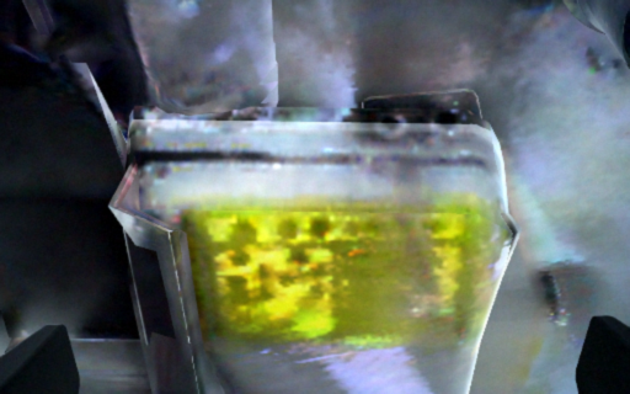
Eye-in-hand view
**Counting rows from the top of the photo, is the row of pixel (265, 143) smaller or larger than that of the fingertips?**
Smaller

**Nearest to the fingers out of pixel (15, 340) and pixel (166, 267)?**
Pixel (166, 267)

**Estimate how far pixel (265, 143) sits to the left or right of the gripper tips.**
1.0cm left

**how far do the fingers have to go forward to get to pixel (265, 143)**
2.4cm

